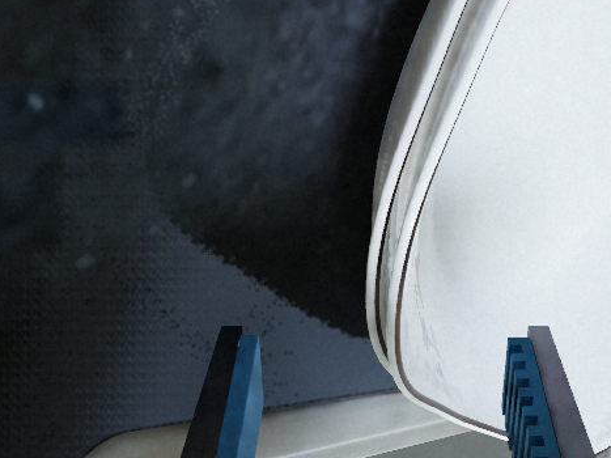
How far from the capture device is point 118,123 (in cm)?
16.1

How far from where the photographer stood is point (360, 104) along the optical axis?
202 mm

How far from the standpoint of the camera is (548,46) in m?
0.214

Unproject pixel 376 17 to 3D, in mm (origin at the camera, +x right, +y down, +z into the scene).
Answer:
(17, -49, 194)

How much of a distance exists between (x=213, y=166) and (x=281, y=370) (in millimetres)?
67

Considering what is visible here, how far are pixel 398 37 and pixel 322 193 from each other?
42mm

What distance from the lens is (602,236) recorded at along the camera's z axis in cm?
28.6

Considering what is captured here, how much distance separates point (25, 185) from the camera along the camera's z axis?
0.154m

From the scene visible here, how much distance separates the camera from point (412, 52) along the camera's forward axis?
0.177m

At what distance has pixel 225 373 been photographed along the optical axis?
141 millimetres

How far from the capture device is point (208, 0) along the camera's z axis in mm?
162

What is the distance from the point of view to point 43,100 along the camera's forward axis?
0.490 feet

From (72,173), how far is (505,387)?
0.087 m

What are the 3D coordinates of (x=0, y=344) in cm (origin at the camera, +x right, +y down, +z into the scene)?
(-5.6, 2.1, 16.5)

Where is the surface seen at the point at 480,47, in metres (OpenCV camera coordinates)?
(0.033, -0.034, 0.155)
